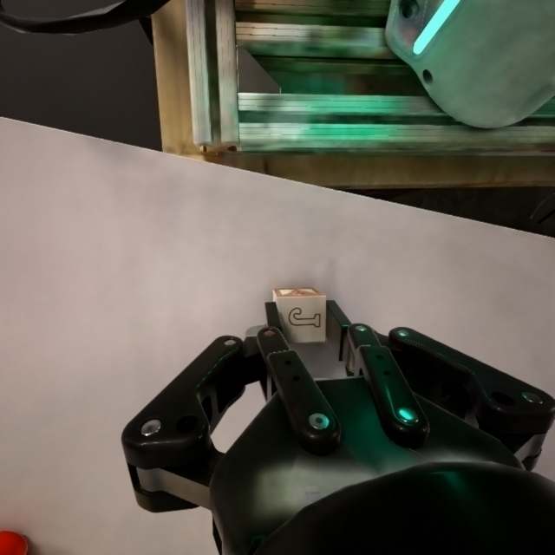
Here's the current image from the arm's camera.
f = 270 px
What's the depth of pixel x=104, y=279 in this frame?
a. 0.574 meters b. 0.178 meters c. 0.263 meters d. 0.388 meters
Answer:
b
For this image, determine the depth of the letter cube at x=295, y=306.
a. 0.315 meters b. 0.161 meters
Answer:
b
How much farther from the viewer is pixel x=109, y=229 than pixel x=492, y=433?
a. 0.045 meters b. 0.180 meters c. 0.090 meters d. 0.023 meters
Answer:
c
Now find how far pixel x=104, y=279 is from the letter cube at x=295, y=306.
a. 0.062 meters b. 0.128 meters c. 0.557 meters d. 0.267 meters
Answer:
b
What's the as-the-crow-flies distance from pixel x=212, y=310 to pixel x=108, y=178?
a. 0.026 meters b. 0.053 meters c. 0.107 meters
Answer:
c
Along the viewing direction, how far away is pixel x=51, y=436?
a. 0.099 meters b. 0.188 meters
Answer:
b
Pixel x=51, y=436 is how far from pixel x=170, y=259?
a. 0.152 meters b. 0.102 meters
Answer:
a
